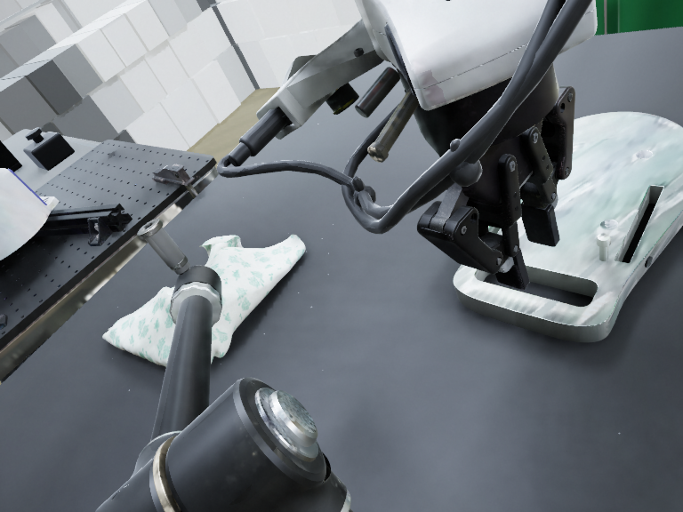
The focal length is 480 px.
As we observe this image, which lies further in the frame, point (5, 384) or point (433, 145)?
point (5, 384)

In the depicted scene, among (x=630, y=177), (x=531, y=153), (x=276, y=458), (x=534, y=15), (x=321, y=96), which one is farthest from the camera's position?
(x=630, y=177)

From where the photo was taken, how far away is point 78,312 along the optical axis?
0.660 metres

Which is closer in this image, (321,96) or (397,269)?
(321,96)

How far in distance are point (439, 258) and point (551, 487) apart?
0.761ft

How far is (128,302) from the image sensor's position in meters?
0.632

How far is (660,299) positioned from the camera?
1.211 feet

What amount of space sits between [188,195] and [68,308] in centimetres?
24.8

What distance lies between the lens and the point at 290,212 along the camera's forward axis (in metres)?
0.643

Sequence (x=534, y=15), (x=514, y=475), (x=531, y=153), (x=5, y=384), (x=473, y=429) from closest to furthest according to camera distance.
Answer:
(x=534, y=15) < (x=531, y=153) < (x=514, y=475) < (x=473, y=429) < (x=5, y=384)

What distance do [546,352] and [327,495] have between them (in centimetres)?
29.2

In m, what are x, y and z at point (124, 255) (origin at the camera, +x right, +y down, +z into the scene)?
(-0.333, -0.001, 0.740)

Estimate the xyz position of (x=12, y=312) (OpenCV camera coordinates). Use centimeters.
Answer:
(-47.0, 8.1, 68.9)

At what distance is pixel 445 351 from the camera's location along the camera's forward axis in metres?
0.405

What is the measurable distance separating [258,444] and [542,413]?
0.283 meters

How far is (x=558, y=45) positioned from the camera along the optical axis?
0.397ft

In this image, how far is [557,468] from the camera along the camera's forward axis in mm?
313

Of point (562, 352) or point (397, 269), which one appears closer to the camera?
point (562, 352)

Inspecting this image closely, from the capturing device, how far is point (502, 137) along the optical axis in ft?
0.784

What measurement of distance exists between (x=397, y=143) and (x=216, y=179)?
0.312 m

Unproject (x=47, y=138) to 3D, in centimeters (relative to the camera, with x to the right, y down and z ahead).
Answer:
(-70.8, -28.4, 116.0)

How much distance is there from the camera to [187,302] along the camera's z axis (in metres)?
0.283

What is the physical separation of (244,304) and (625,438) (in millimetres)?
351
